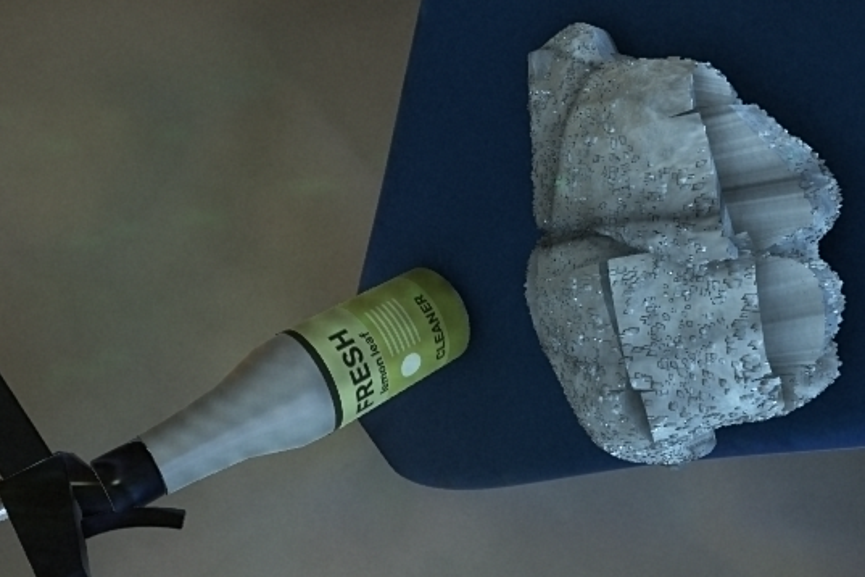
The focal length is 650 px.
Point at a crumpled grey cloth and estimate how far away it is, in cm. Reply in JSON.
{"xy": [656, 269], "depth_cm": 21.4}
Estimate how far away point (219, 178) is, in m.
0.698
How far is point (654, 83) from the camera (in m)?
0.211
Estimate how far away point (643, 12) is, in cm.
24.9
